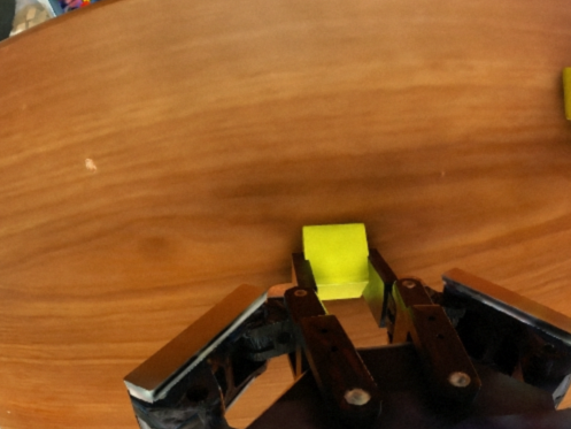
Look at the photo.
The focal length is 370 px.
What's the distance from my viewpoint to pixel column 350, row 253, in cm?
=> 16.1 cm
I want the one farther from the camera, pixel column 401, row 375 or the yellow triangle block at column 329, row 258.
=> the yellow triangle block at column 329, row 258
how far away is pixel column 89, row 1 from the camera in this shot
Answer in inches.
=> 28.1 in
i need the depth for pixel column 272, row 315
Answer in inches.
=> 4.8 in
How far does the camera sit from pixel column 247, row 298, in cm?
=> 11.6 cm
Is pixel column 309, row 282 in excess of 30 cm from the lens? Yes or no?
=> no
